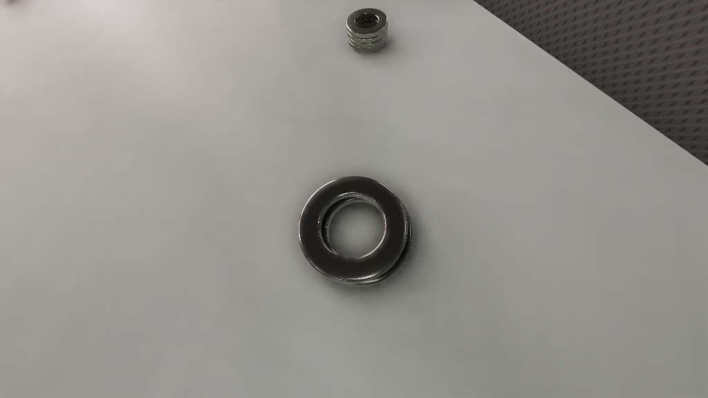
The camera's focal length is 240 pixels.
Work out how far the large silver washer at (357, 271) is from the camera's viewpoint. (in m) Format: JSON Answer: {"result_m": 0.071}
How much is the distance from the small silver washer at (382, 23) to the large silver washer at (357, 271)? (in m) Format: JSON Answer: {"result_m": 0.110}
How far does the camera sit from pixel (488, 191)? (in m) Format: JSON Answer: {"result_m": 0.085}
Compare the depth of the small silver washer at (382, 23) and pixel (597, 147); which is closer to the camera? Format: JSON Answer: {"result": "pixel (597, 147)"}
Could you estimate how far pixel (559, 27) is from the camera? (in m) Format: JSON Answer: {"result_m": 0.128}
